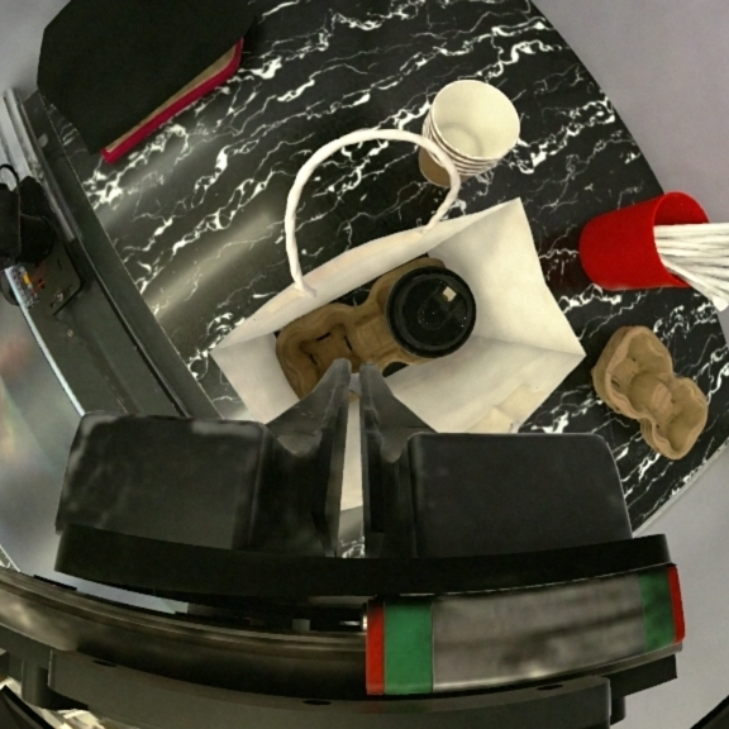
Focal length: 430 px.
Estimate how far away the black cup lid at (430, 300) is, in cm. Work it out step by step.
Physical size ≈ 8.9 cm
Edges: (430, 265), (430, 358)
Apparent size = 358 - 265 = 93 px
Depth = focal length × physical size / apparent size = 430 × 8.9 / 93 = 41.2 cm
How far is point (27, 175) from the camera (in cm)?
43.1
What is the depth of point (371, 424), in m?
0.093
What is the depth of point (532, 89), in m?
0.487
